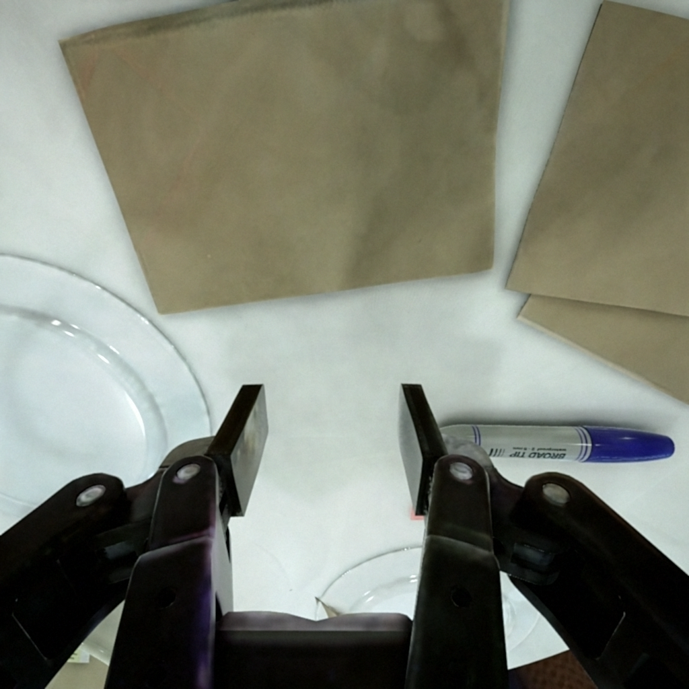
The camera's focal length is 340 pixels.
Looking through the camera, the marker seen at (496, 445) is about 18.9 centimeters away.
The estimated depth of pixel (576, 324) from the camera is 17.5 centimeters.
Of pixel (316, 184) and pixel (189, 345), the shallower in depth is pixel (316, 184).
Relative to the camera, the brown napkin seen at (321, 138) sits at a depth of 13.9 centimeters.
Relative to the camera, pixel (76, 266) sits at a depth of 16.3 centimeters.
Along the camera's viewing axis, pixel (278, 191) is 14.7 centimeters out.
The picture puts pixel (603, 617) at a depth of 6.6 centimeters.
